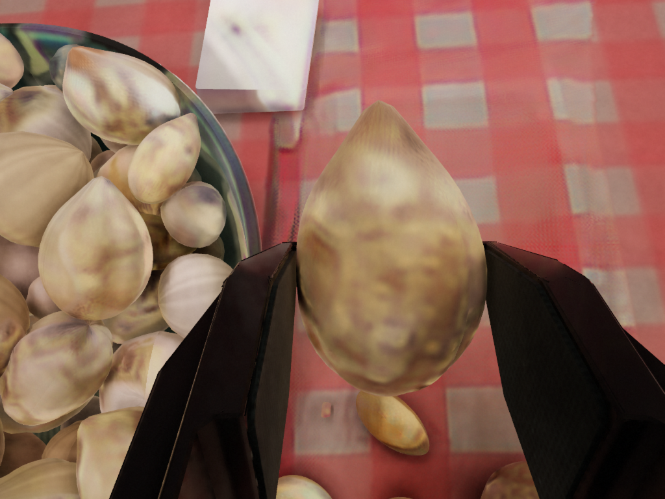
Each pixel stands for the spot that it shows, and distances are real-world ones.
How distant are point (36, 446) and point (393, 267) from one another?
19.2 cm

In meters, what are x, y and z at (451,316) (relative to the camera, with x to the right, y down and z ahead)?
(0.022, 0.012, 0.091)

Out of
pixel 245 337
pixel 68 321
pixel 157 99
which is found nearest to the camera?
pixel 245 337

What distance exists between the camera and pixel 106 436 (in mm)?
152

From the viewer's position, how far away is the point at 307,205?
3.87 inches

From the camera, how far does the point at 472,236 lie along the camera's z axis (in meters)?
0.095

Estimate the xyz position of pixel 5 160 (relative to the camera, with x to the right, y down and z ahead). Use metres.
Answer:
(-0.109, -0.030, 0.165)

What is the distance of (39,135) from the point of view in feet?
0.583

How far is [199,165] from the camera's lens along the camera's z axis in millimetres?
235

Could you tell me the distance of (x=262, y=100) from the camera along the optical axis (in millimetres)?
295

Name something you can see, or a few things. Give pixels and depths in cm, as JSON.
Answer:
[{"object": "mottled beige-brown teardrop", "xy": [371, 271], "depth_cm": 8.7}]

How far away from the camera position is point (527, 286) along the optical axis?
0.261 ft

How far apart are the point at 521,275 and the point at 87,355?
145mm

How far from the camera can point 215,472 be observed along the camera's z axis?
0.200 ft

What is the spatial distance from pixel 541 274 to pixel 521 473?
159mm

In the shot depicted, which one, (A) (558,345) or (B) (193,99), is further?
(B) (193,99)

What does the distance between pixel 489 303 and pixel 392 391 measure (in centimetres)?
2.6

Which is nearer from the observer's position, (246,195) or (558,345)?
(558,345)
